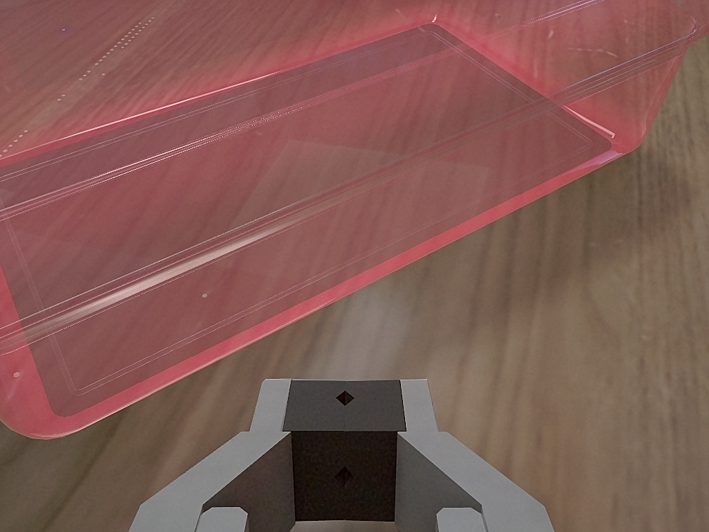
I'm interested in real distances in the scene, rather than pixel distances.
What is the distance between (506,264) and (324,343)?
0.185ft

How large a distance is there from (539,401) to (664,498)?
0.031 m

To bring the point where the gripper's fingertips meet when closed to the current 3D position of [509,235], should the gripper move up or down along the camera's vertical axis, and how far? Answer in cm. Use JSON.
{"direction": "up", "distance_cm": 3.5}

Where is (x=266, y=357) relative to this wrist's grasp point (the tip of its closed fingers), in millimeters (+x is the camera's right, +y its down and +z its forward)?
(-20, -4, 37)

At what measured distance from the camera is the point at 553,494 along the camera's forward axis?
128 mm

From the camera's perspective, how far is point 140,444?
135 millimetres

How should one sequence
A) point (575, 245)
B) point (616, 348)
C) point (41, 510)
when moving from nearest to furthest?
1. point (41, 510)
2. point (616, 348)
3. point (575, 245)

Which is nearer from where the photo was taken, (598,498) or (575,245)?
(598,498)

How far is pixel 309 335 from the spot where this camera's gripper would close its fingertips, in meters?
0.043

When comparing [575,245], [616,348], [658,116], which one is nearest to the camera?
[616,348]

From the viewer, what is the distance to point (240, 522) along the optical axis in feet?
0.241

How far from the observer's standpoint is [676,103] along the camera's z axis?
0.221 m

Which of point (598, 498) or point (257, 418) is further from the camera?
point (598, 498)

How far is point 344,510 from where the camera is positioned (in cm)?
9.8

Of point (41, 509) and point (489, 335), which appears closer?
point (41, 509)

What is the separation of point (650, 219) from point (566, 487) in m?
0.091

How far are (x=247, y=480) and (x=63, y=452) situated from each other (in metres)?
0.071

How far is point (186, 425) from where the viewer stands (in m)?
0.138

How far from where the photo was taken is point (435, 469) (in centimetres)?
8.4

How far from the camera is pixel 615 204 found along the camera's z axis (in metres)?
0.186

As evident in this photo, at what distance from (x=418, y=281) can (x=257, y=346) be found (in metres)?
0.047

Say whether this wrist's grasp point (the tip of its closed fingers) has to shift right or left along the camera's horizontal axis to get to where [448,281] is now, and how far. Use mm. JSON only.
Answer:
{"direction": "right", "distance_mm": 27}

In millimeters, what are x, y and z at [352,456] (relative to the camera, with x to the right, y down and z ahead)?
(0, 29, 94)

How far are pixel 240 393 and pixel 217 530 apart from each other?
0.072 m

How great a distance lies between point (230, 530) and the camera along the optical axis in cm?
7.2

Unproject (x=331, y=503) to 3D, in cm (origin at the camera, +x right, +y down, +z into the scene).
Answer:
(-0.4, 3.8, 9.8)

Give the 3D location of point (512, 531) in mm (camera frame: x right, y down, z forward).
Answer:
(19, 32, 72)
